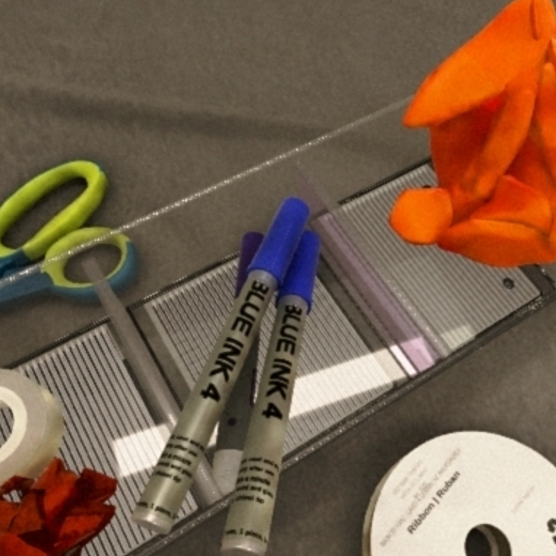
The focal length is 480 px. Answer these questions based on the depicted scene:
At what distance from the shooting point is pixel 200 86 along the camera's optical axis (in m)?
0.348

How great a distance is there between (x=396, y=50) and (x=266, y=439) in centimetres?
31.0

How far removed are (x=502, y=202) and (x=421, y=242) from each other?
46 millimetres

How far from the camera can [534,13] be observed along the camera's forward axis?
21.3cm

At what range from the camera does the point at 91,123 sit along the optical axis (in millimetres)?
332

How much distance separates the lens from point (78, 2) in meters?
0.390

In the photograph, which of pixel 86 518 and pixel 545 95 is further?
pixel 545 95

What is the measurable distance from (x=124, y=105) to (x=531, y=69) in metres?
0.242

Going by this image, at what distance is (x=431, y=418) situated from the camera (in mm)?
234

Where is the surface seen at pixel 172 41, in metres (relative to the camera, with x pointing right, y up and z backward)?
(-0.071, 0.161, -0.370)

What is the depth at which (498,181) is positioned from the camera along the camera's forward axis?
22.7cm

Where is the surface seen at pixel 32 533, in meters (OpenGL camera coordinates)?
(-0.098, -0.104, -0.190)

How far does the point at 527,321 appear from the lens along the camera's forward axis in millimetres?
259

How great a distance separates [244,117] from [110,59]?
0.106 meters

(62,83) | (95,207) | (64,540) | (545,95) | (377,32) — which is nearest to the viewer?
(64,540)

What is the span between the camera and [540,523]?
0.621ft

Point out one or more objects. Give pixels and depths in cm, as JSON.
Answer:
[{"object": "marker", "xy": [171, 475], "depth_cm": 16.2}, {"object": "white ribbon spool", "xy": [445, 489], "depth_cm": 19.7}]
